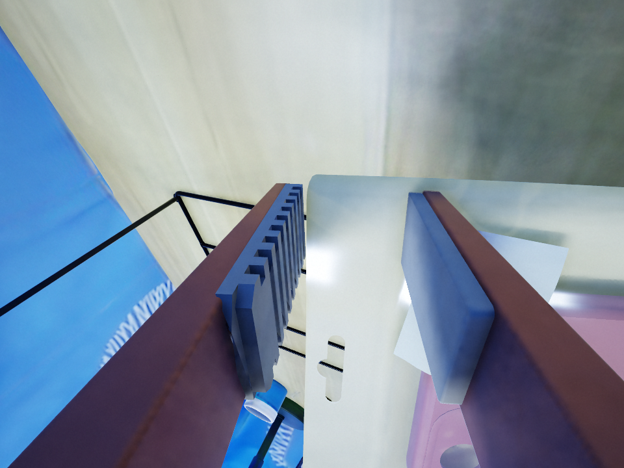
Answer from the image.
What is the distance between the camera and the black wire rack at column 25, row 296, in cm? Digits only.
18.9

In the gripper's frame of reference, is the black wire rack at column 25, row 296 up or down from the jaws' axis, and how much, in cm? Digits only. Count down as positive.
9.4

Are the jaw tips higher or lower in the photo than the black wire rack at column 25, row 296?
higher

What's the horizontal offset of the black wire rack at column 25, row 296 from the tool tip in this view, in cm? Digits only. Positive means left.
21.3

